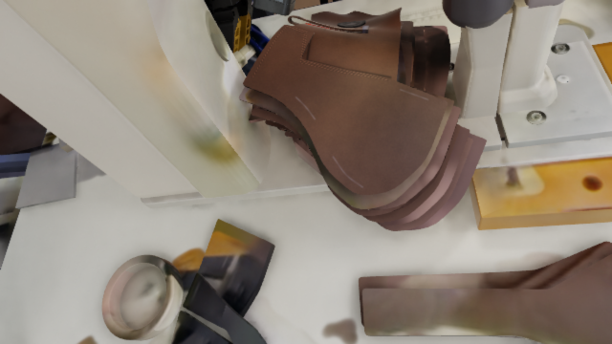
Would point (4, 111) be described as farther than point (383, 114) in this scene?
Yes

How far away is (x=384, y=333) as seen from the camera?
34.0cm

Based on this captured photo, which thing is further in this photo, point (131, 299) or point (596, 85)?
point (131, 299)

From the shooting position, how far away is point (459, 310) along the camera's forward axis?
33.0cm

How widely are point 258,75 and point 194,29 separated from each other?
63 millimetres

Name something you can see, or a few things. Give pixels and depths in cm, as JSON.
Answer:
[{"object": "tape roll", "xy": [146, 313], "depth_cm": 42.3}]

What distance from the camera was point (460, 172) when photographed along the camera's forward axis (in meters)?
0.342

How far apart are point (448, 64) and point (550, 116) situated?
4.28 inches

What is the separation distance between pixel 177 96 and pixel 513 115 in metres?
0.313

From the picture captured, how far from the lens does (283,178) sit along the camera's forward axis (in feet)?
1.391

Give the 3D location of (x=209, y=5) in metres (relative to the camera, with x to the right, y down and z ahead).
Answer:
(-0.105, -0.182, 0.424)

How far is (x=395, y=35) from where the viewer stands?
1.230ft

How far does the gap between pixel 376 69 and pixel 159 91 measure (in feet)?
0.584

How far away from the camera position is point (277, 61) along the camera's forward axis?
1.118 feet

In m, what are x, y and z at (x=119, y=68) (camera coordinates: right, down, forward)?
(-0.133, -0.074, 0.276)

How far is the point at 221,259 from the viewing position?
0.415 m

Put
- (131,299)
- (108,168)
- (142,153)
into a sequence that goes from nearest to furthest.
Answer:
(142,153) → (108,168) → (131,299)

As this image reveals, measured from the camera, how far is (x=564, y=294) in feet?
1.025
